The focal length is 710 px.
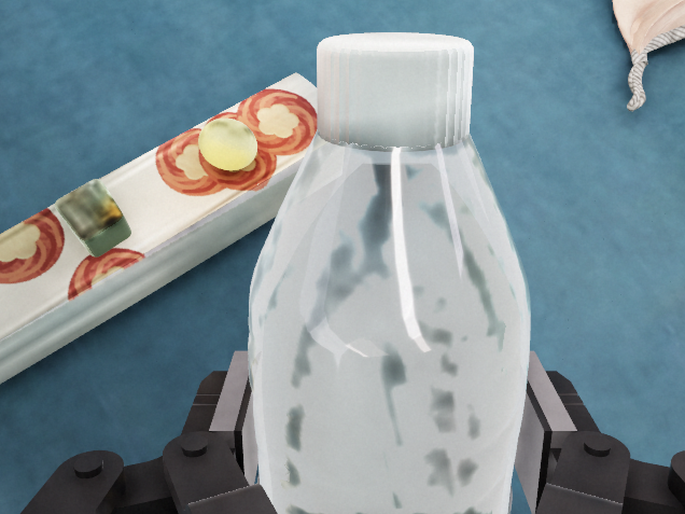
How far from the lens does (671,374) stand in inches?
12.81

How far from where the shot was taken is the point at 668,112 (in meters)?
0.384

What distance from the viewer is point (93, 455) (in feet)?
0.425

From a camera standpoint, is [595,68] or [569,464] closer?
[569,464]

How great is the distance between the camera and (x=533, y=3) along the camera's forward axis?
0.409 metres

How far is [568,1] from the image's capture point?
0.411 m

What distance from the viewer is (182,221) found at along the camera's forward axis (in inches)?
11.71

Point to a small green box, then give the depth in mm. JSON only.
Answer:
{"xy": [100, 233], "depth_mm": 275}

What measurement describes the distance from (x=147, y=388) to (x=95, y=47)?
0.190m

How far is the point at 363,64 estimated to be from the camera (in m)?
0.124

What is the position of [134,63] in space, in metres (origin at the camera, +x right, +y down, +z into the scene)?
(-0.112, -0.104, 0.378)

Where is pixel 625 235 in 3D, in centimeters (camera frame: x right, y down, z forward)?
(14.2, -1.1, 35.2)

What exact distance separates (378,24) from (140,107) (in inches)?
5.50

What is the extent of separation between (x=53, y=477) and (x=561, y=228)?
0.283 m

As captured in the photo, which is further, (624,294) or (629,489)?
(624,294)

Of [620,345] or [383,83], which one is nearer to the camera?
[383,83]

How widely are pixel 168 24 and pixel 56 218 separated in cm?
14.8

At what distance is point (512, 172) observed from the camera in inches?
14.30
